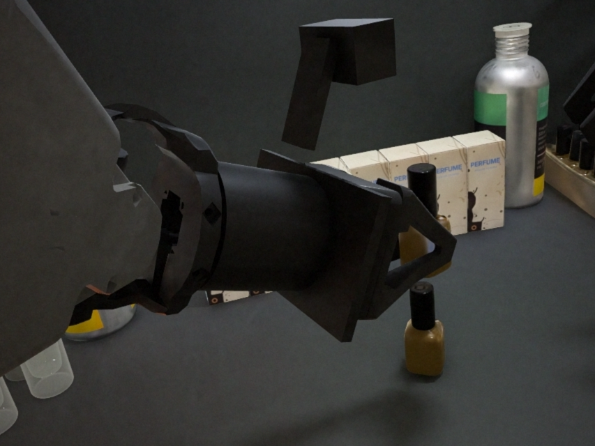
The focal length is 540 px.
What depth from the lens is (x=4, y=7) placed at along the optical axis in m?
0.093

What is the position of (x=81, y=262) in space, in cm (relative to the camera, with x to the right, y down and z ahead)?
(-5.9, 1.1, 14.6)

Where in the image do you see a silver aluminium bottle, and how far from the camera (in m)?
(513,107), 0.528 m

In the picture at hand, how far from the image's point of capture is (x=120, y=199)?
16.0cm

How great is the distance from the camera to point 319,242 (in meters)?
0.238

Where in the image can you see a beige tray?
(591,192)

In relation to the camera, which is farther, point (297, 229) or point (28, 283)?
point (297, 229)

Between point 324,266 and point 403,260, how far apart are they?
91 millimetres

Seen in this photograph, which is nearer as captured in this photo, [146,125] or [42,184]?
[42,184]

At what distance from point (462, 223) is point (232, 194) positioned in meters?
0.373

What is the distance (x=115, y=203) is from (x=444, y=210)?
16.52 inches

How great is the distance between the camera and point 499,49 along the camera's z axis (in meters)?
0.531

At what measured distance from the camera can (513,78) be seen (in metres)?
0.519

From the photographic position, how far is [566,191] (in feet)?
1.888

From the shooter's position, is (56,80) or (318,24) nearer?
(56,80)

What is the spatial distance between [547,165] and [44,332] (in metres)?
0.584

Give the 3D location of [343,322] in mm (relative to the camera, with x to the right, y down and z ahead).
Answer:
(20, 42, 231)

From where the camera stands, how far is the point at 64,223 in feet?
0.433

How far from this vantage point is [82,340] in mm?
463
